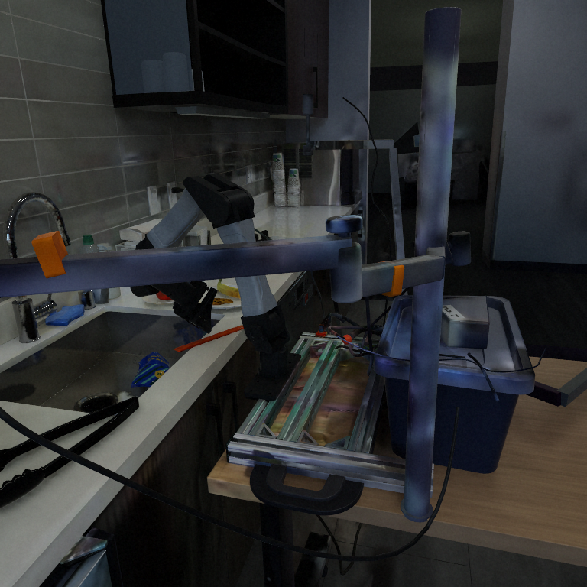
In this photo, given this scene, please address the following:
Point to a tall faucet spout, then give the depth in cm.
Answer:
[35, 197], 129.1 cm

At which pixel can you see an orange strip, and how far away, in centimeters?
(192, 345), 123.6 centimeters

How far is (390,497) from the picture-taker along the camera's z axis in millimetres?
757

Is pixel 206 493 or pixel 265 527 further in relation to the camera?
pixel 206 493

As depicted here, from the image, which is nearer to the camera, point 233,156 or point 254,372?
point 254,372

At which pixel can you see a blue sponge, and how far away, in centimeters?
(77, 312), 143.6 centimeters

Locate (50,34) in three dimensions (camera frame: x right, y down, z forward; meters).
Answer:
(-0.700, -0.747, 1.389)

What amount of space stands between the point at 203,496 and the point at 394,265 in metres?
0.920

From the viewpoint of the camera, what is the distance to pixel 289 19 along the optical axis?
2.515m

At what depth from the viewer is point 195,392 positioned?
1.064 m

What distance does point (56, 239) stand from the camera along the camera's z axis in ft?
1.263

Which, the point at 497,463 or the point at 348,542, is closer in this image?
the point at 497,463

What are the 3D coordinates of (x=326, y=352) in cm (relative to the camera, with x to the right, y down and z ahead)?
(8.0, 14.3, 116.7)

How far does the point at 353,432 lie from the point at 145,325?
0.904 meters

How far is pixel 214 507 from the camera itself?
4.083 feet

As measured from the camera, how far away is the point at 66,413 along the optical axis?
3.125ft

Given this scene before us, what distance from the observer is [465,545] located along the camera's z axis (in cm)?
168.7

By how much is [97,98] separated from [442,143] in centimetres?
142.5

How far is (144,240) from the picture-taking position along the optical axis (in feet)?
3.629

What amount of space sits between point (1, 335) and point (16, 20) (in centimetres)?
83.1
